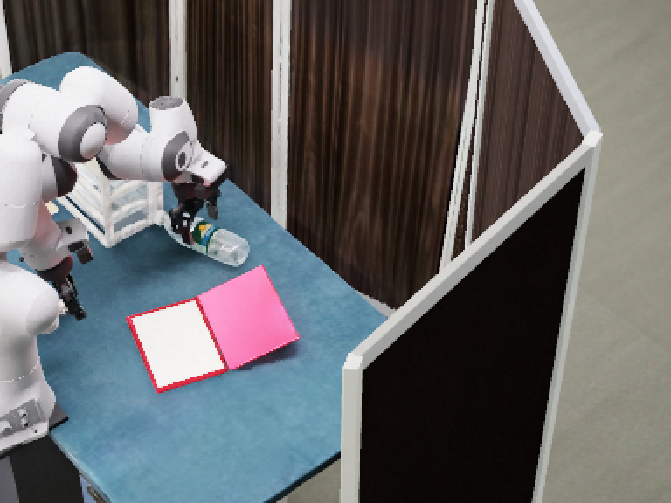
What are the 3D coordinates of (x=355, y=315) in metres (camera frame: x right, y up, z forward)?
(0.042, -0.132, 3.354)

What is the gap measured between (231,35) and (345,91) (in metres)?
0.424

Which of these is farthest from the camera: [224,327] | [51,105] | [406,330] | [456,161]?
[456,161]

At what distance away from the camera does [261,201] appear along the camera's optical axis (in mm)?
4150

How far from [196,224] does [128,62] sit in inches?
34.65

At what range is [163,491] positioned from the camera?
9.952ft

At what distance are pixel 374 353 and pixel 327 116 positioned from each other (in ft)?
6.023

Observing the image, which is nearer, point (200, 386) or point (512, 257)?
point (512, 257)

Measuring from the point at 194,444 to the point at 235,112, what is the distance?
1.199 meters

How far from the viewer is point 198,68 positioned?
13.690 feet

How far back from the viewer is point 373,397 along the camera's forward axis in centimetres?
202.9

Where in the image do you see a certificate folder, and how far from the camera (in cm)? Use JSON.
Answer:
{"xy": [187, 346], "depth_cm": 328.0}

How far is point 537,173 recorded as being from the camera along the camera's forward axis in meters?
2.524

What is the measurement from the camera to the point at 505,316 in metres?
2.260

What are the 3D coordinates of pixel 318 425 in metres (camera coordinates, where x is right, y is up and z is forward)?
(-0.032, -0.338, 3.149)

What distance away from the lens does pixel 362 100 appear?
3.635 m

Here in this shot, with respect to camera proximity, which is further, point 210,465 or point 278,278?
point 278,278

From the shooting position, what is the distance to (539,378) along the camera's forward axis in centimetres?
249.8
